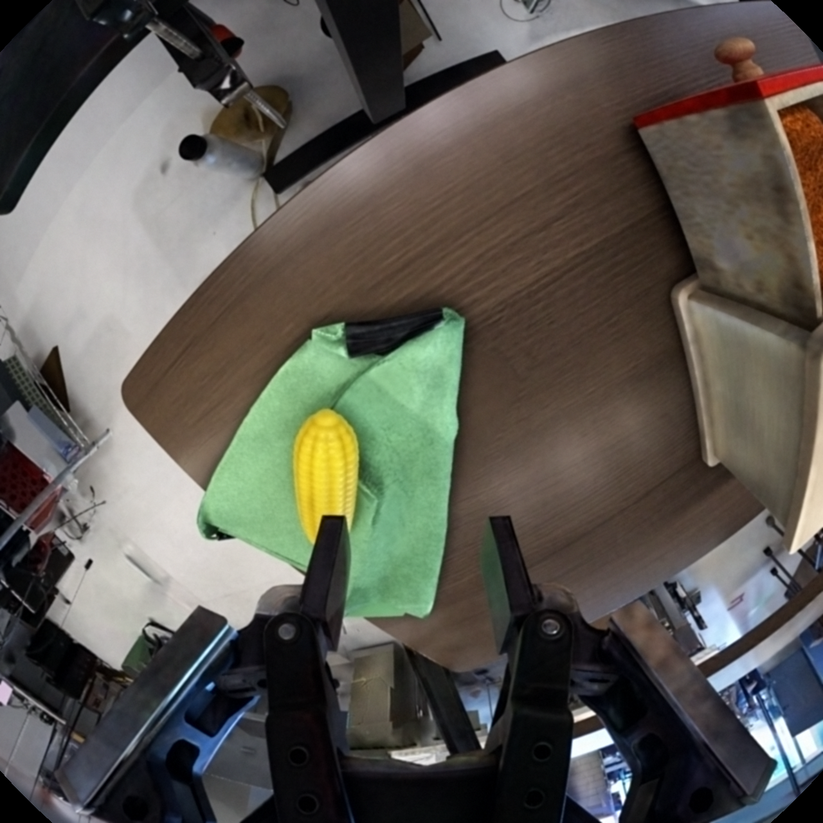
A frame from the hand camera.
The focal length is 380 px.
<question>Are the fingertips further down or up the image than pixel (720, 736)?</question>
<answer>Up.</answer>
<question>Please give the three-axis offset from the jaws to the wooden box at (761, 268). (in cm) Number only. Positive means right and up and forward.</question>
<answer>(15.6, 9.6, 3.8)</answer>
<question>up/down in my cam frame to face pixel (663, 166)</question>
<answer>up</answer>
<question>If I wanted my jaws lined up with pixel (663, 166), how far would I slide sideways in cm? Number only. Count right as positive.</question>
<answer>12.6</answer>
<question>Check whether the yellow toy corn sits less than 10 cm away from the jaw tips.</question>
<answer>Yes.</answer>
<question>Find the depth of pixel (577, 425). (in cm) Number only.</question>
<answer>21.7</answer>
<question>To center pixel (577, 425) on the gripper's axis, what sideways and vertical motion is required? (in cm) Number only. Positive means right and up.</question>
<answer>(10.1, -1.8)</answer>
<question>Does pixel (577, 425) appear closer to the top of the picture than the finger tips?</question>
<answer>Yes.</answer>
